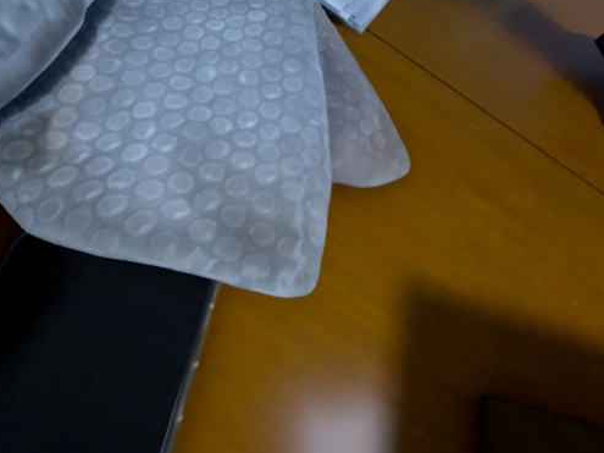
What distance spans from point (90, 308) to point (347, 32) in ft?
0.772

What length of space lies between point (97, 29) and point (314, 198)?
0.412 ft

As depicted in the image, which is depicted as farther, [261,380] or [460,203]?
[460,203]

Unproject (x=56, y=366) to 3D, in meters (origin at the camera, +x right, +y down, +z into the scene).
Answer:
(-0.086, 0.050, 0.090)

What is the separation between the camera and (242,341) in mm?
113

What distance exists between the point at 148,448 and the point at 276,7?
0.664ft

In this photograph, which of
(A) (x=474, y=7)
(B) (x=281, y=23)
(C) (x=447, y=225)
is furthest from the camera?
(A) (x=474, y=7)

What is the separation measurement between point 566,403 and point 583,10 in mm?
438

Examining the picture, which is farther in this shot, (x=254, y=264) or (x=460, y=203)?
(x=460, y=203)

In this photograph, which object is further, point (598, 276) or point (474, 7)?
point (474, 7)

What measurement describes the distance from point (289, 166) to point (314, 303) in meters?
0.068

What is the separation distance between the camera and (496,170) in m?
0.179

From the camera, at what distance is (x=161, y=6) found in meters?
0.132

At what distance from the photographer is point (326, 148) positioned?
11.4cm

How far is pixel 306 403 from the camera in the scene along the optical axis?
0.108m

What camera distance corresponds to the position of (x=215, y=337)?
111 millimetres

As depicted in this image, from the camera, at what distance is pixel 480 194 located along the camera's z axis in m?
0.168

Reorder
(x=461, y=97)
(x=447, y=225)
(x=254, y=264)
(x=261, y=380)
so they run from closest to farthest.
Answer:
(x=254, y=264)
(x=261, y=380)
(x=447, y=225)
(x=461, y=97)

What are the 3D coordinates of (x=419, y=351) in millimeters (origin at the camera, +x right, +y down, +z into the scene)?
(62, 66, 125)

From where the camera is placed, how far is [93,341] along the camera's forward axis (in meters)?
0.095

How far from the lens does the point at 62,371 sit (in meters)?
0.090

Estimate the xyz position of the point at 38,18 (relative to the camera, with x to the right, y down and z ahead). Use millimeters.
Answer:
(-81, -64, 85)

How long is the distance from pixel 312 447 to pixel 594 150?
1.050ft
